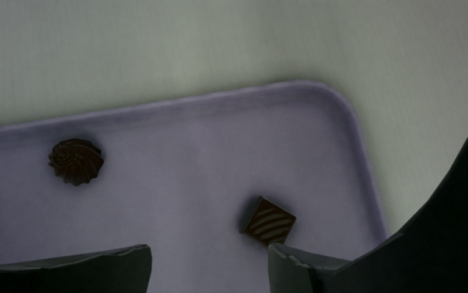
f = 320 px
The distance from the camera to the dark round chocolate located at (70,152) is 18.6cm.
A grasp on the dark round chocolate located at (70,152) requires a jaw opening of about 3.0cm.
